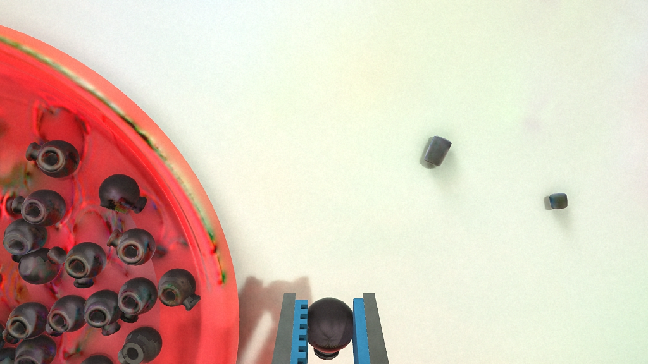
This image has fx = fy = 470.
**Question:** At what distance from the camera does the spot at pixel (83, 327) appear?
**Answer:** 223 mm

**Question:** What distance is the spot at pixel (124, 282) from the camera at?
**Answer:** 220 mm

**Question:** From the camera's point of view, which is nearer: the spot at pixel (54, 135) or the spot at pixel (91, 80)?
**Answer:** the spot at pixel (91, 80)

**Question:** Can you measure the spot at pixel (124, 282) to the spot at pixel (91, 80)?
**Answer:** 94 mm

